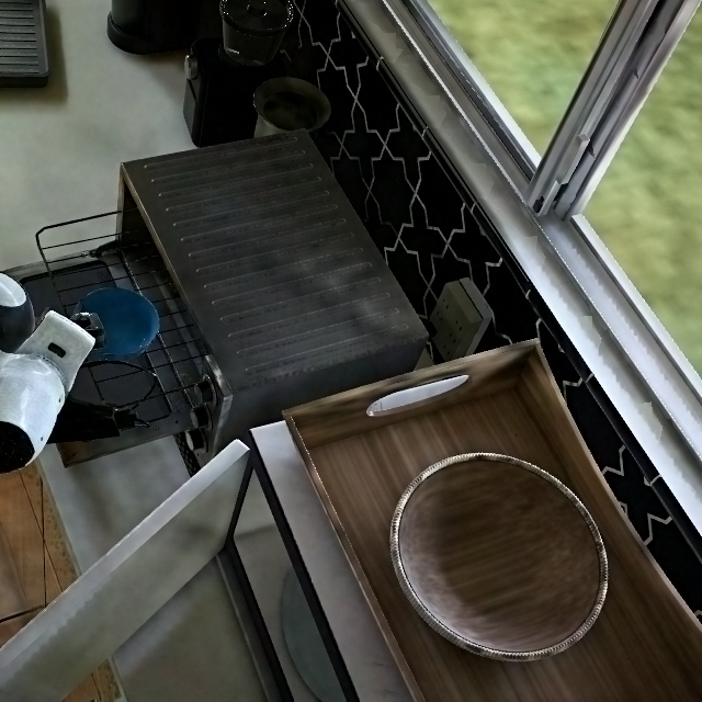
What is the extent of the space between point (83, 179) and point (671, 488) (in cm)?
110.6

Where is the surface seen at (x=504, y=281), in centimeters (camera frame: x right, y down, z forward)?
(21.9, -10.0, 158.2)

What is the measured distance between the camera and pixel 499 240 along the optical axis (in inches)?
61.43

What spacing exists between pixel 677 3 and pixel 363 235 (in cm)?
53.7

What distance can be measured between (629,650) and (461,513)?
24.3cm

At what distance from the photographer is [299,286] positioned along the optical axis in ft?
5.029

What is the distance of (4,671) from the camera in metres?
1.119

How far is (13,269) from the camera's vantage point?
1.676m

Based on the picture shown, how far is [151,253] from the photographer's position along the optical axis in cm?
174.3

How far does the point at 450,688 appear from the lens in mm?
1189

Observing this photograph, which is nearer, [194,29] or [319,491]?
[319,491]

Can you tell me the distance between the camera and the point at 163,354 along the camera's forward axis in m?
1.643

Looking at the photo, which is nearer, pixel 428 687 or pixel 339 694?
pixel 428 687

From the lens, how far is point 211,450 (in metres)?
1.523

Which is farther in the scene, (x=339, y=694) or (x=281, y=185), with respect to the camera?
(x=281, y=185)

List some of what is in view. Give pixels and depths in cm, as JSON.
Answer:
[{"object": "wooden bowl", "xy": [488, 522], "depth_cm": 130.0}]

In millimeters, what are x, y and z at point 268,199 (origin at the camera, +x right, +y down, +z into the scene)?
(-121, -222, 1615)

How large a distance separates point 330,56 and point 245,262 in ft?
1.706
